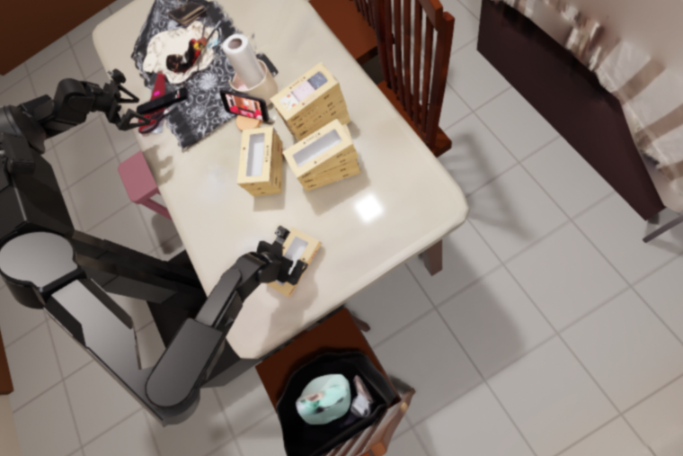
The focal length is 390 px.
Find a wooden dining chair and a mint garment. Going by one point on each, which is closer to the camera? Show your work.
Wooden dining chair: at (279, 368), depth ≈ 140.7 cm
Mint garment: at (332, 396), depth ≈ 113.2 cm
Comparison: 113.2 < 140.7
Closer to the camera: mint garment
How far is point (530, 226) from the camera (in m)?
1.79
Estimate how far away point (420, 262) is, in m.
1.84
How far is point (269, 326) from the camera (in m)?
1.09
